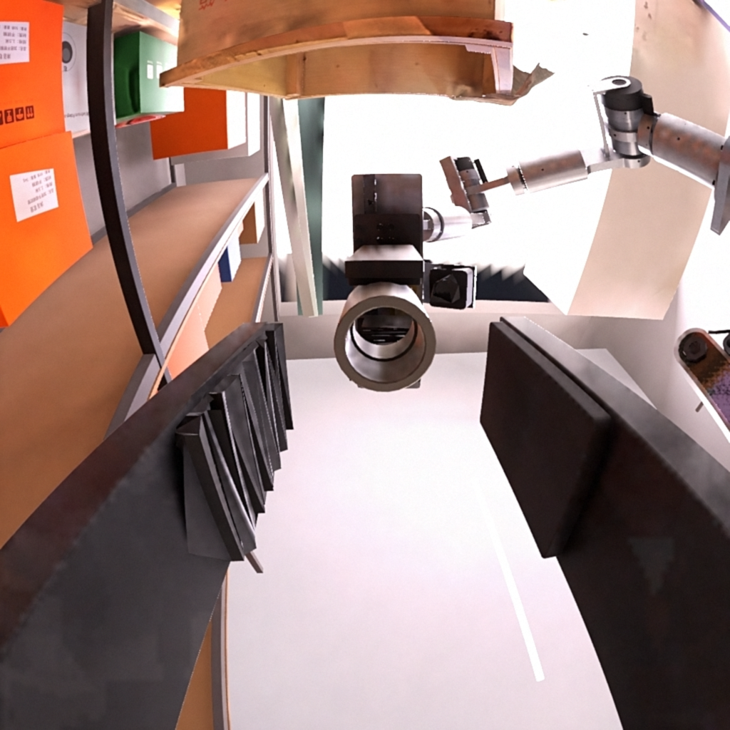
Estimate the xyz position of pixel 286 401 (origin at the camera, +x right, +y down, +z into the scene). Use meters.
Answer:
(-0.019, 0.009, 0.083)

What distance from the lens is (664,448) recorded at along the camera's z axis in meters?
0.028

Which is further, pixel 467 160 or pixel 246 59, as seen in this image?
pixel 467 160

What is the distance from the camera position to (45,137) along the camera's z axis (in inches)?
6.67

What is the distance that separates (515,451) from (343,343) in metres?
0.064

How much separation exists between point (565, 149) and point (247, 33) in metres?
0.504

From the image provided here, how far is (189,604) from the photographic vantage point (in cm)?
3.5

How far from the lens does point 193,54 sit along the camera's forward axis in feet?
0.929

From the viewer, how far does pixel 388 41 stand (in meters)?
0.231

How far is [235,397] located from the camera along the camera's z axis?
0.052 meters

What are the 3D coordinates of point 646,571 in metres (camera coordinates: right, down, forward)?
(0.031, 0.023, 0.026)

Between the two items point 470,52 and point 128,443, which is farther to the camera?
point 470,52

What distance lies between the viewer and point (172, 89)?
409mm

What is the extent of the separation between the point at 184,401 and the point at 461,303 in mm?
185

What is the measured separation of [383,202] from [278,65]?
525mm

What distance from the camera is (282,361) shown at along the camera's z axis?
81 mm

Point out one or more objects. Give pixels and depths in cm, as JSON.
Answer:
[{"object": "grey pipe fitting", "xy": [401, 361], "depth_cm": 12.7}]

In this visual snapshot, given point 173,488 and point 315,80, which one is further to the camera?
point 315,80
